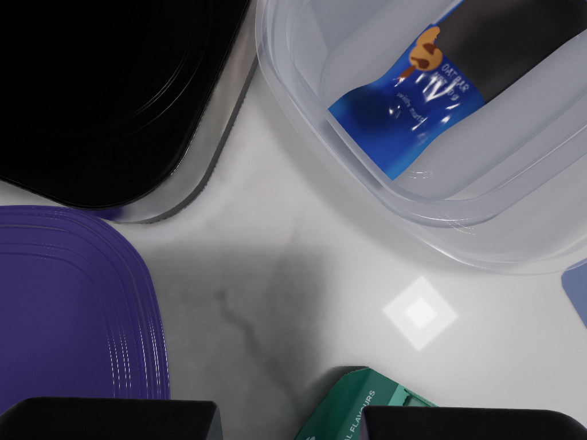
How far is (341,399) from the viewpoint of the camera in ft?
0.720

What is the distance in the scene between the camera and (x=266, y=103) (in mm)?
256

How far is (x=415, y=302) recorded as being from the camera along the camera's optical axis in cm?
23.8

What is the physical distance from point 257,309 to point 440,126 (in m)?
0.112

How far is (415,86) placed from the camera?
0.752 feet

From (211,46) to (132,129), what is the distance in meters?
0.044

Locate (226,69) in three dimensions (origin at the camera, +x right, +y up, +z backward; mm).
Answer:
(-26, 59, -214)

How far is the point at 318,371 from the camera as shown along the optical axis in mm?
237

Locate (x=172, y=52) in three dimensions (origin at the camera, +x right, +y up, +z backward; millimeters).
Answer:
(-47, 65, -211)

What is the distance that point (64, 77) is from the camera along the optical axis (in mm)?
213

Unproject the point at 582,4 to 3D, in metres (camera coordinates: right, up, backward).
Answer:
(0.125, 0.093, -0.235)

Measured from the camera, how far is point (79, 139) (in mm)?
210

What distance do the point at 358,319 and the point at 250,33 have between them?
0.428ft

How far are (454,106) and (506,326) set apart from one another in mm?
96

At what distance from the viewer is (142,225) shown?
25.2cm

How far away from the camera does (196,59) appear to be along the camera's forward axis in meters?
0.210

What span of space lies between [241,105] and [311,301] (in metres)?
0.095

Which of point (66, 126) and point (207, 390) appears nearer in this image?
point (66, 126)

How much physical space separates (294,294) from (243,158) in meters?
0.067

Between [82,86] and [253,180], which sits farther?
[253,180]
